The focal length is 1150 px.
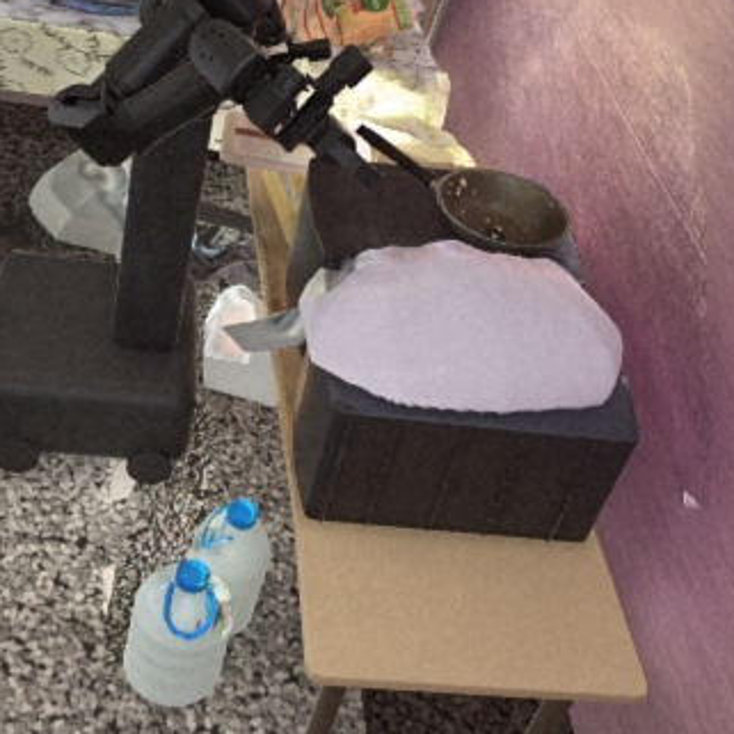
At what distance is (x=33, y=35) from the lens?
2532 mm

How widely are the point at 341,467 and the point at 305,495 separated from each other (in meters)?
0.105

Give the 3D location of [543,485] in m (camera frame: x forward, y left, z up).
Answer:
(1.823, -0.273, -0.184)

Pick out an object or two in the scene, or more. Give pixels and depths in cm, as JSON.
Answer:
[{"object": "black box", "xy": [515, 488], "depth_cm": 182.0}, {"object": "clear water bottle", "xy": [156, 655], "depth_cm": 197.5}, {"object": "floral tablecloth", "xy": [24, 60], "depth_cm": 259.8}]

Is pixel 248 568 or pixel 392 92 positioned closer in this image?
pixel 248 568

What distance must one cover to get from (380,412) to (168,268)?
766mm

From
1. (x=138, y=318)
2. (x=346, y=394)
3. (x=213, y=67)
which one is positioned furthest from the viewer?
(x=138, y=318)

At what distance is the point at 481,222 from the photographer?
2.146 meters

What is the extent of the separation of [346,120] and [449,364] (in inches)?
47.45

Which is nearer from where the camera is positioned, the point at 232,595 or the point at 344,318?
the point at 344,318

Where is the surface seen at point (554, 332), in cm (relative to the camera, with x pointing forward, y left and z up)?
(177.8, -28.6, 5.3)

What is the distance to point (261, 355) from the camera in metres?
2.662

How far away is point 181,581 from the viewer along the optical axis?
1941 mm

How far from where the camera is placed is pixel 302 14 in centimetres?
269.0

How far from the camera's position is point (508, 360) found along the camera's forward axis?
173.4 cm

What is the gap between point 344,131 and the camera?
1.631 m

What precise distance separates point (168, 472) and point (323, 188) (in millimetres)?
722

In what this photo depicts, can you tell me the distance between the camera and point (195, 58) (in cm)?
155.7
